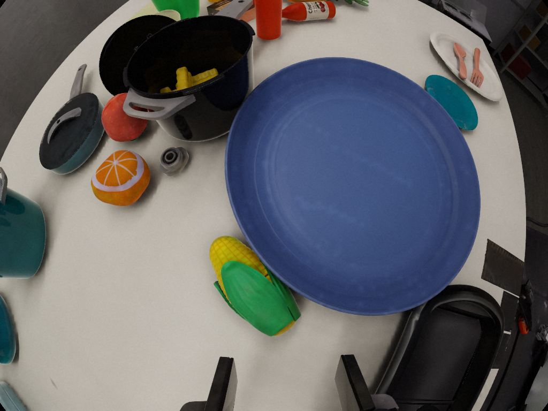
| the blue plate at pixel column 354, row 209 camera range | 19.2 cm |
| viewer distance to the red ketchup bottle at pixel column 264, row 29 | 24.7 cm |
| farther one between the toy corn at pixel column 256, row 291 and the pan at pixel column 83, row 153 | The pan |
| straight-line distance pixel column 367, row 77 to the pan at pixel column 83, row 153 | 33.7 cm |
| depth at pixel column 37, row 189 | 20.8 cm |
